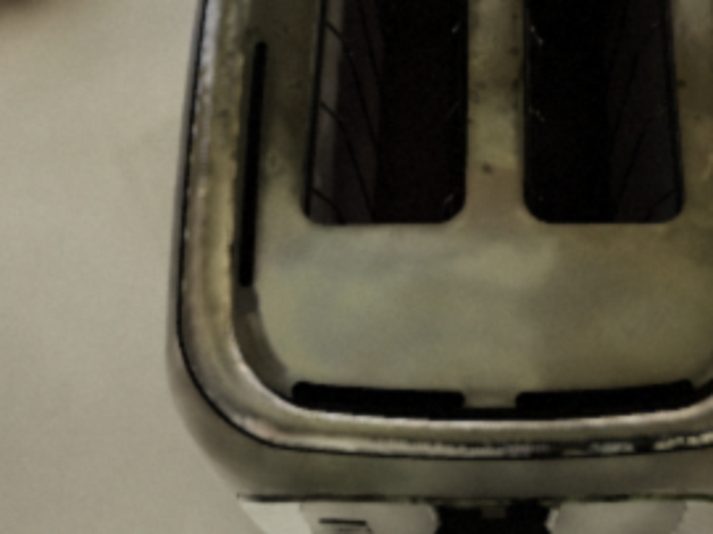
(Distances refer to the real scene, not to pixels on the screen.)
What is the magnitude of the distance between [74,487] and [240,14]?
0.231 metres

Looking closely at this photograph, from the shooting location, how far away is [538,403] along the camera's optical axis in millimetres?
172

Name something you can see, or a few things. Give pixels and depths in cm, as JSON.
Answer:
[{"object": "silver toaster", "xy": [548, 209], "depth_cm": 31.0}]

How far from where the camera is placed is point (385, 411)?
33.2cm

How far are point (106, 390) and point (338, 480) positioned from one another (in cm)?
22.6

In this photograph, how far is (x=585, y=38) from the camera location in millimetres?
332

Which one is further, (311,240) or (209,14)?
(209,14)

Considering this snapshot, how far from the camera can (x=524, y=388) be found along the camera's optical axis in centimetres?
17.4

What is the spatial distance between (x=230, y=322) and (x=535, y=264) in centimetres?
6.4

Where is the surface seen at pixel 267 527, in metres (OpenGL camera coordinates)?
(-0.022, -0.068, -0.237)

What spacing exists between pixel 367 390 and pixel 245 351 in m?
0.026

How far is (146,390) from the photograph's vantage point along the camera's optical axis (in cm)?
38.0

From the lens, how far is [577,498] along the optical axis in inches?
6.81

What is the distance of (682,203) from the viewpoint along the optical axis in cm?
18.5

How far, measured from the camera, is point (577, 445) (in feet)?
0.538

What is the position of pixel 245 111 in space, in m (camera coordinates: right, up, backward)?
(-0.023, 0.035, -0.202)
